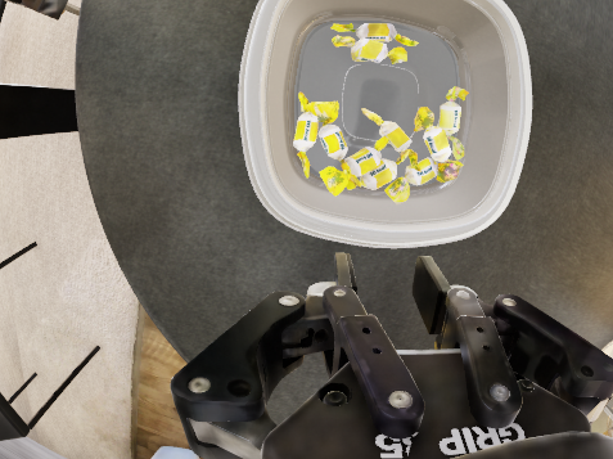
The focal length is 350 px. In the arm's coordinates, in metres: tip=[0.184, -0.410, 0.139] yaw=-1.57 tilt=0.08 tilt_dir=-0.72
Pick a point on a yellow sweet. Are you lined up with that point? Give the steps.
Yellow sweet: at (360, 50)
Where the gripper would land: (367, 246)
Gap right in the image ≈ -0.005 m
Gap up in the image ≈ 0.124 m
Image right, in the arm's axes = (cos(yaw), sin(yaw)) = (cos(-1.57), sin(-1.57)) = (0.001, -1.000)
Image up, in the arm's axes = (-sin(yaw), cos(yaw)) = (1.000, 0.001)
Move = gap right × image right + gap up × image up = -0.005 × (0.001, -1.000) + 0.124 × (1.000, 0.001) = (0.124, 0.005) m
New position = tip + move = (0.184, -0.410) + (0.124, 0.005) = (0.308, -0.405) m
Length of the move = √(0.124² + 0.005²) = 0.124 m
Lined up (within 0.02 m)? 0.124 ≥ 0.02, so no
